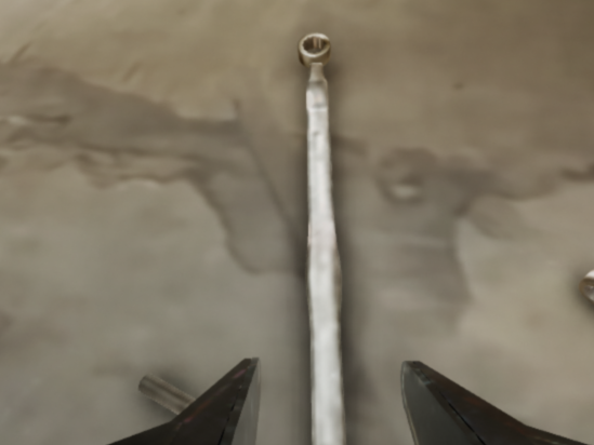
Does the point at (x=18, y=127) or the silver ring wrench near (x=325, y=294) sit farther from the camera? I think the point at (x=18, y=127).
Report the point-to-point distance between the silver ring wrench near (x=325, y=294) and the small metal bolt near (x=153, y=387). About 55 mm.
From this vantage point, how far off is the small metal bolt near (x=153, y=387)? Roughly 135 mm.
the camera and the point at (x=95, y=372) more than 83 mm apart? Yes.
